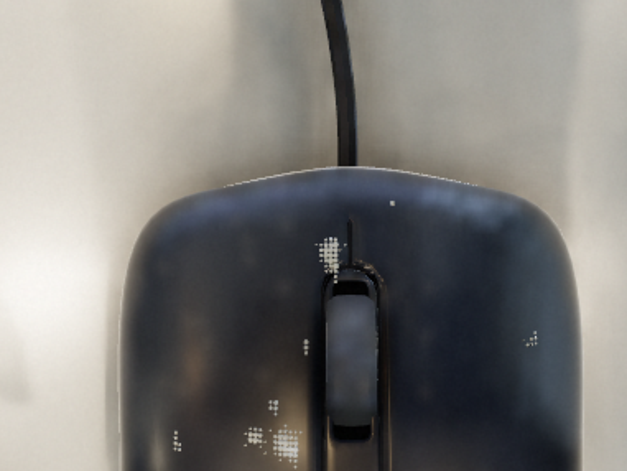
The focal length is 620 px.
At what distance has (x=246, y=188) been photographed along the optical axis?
3.20 inches

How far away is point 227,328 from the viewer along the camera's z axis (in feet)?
0.253

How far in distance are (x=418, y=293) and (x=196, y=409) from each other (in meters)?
0.031

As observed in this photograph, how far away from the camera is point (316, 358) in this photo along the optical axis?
7.5 centimetres

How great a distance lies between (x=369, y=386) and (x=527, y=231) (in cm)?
2.9

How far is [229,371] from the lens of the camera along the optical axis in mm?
76

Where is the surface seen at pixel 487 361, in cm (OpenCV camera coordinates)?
(2.1, 1.5, 7.5)

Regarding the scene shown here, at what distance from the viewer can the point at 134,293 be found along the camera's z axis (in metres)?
0.084

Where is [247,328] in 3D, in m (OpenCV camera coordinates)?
(-0.008, 0.011, 0.077)

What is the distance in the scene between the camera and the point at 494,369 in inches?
2.97

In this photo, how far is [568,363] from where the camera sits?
3.14 inches

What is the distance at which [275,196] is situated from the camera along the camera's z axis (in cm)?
8.0

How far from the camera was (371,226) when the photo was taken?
78 millimetres

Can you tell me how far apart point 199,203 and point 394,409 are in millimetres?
36

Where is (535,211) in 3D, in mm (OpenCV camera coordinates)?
(30, -3, 82)
